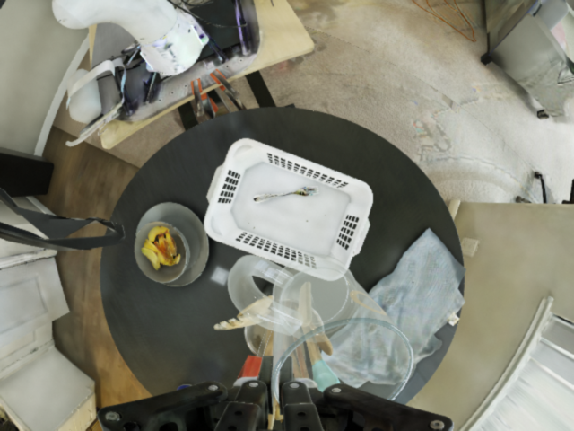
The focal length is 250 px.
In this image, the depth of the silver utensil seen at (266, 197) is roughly 0.548 metres.
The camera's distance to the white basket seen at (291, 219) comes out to 0.557 metres.
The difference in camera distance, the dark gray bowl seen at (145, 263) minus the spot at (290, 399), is 0.430 metres.
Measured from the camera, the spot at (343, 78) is 1.271 metres away.
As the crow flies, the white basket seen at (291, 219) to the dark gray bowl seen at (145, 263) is 0.359 metres.
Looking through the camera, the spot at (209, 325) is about 0.575 metres away.
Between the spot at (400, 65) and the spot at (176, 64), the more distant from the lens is the spot at (400, 65).
